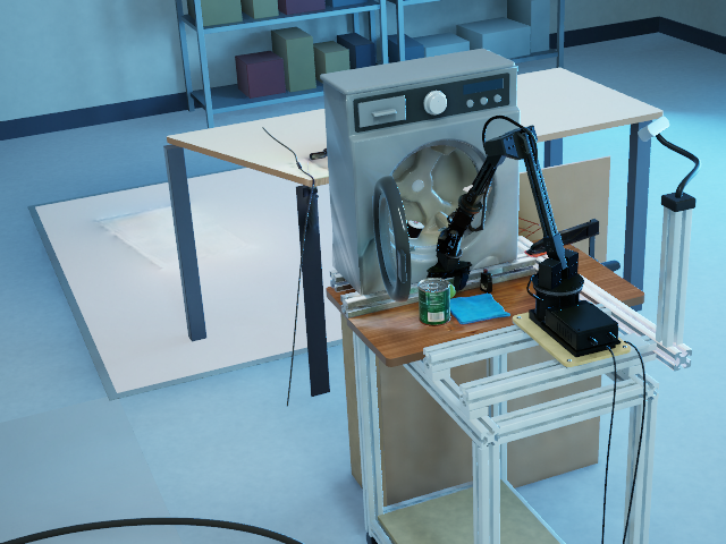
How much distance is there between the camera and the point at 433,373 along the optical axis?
2.232m

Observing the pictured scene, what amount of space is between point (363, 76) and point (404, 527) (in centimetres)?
109.2

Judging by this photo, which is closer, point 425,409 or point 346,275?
point 346,275

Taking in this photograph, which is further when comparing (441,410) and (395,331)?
(441,410)

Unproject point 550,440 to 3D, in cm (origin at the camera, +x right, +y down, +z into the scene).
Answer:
(50.0, 44.8, 309.2)

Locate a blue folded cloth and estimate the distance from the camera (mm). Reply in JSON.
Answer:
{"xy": [464, 306], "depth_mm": 2461}

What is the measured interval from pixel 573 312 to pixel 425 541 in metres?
0.806

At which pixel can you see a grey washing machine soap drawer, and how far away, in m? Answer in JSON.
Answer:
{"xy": [381, 116], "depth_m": 2.326}

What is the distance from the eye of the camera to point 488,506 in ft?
7.032

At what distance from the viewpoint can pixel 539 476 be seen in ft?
10.256

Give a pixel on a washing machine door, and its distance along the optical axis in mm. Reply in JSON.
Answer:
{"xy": [393, 215], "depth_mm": 2161}

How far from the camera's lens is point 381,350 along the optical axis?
2.321 m

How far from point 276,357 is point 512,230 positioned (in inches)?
57.73

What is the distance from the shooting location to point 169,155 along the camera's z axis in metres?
3.670

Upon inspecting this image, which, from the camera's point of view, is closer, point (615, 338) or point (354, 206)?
point (615, 338)

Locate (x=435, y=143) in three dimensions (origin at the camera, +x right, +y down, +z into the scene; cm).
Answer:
(15.0, -26.8, 241.8)

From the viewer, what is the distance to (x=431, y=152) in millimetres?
2521

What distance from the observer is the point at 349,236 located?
2.441 m

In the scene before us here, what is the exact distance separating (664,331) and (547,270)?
0.248m

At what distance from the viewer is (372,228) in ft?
7.884
